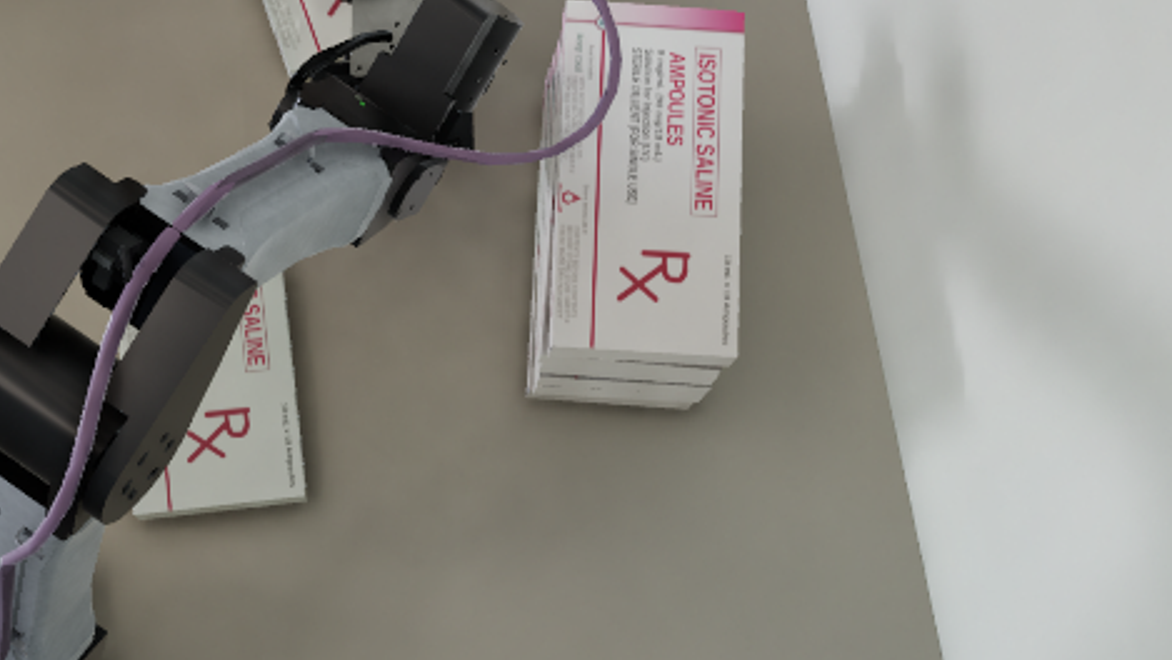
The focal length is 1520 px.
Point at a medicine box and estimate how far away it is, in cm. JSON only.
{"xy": [670, 233], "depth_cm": 92.5}
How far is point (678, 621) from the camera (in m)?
1.026
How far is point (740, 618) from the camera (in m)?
1.029
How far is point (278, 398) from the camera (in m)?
1.012
